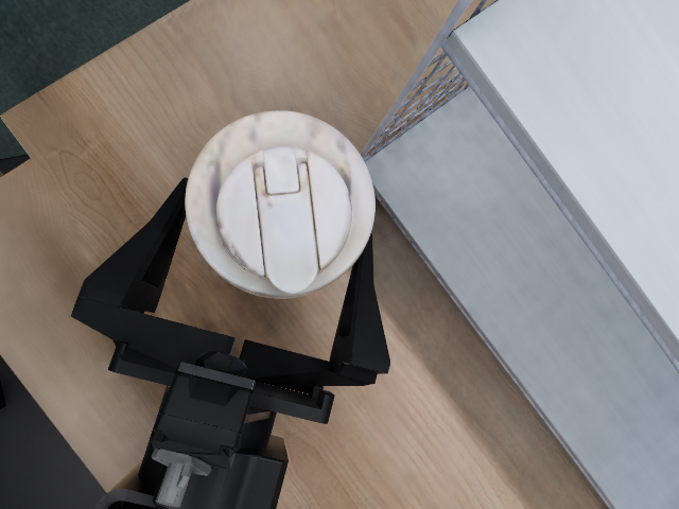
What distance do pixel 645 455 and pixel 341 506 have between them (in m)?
0.251

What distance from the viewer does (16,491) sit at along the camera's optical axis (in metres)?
0.698

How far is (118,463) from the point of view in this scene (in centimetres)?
34.1

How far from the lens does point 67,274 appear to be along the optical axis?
0.346 meters

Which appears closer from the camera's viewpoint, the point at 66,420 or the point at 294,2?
the point at 66,420

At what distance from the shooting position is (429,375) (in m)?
0.377

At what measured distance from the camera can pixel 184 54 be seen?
37.1 cm

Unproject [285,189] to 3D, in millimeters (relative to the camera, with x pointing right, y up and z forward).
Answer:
(-22, 27, 191)

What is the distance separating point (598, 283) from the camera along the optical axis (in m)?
0.388

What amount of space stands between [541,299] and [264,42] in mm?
307

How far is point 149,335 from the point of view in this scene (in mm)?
210

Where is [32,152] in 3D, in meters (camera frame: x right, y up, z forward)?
(-0.229, 0.076, 0.350)

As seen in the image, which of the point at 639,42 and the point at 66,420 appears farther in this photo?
the point at 66,420

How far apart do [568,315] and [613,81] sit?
0.796 ft

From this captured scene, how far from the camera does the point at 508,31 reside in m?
0.181

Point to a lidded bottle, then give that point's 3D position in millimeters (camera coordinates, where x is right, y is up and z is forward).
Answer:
(298, 204), at (-17, 21, 191)

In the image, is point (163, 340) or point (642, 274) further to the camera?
point (163, 340)

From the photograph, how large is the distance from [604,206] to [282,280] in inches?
5.06
